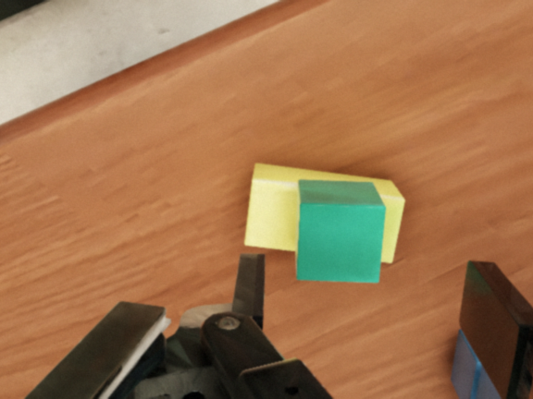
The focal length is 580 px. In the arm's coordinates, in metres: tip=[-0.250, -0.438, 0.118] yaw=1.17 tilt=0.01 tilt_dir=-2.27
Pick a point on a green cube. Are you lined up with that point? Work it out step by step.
Green cube: at (341, 238)
Going straight down, the gripper lands at: (351, 244)
Error right in the picture: about -0.003 m
Error up in the picture: about 0.003 m
Picture right, in the arm's axes = (cos(yaw), sin(yaw)) = (cos(1.17), sin(1.17)) = (0.390, 0.921)
Picture up, in the arm's axes = (-sin(yaw), cos(yaw)) = (-0.921, 0.390)
Move = error right * picture right + error up * picture up = -0.003 * (0.390, 0.921) + 0.003 * (-0.921, 0.390) = (-0.004, -0.002) m
New position = tip + move = (-0.250, -0.438) + (-0.004, -0.002) = (-0.254, -0.440) m
Distance to move = sqrt((-0.004)^2 + (-0.002)^2) = 0.004 m
Lined up (within 0.02 m)? 0.004 < 0.02, so yes
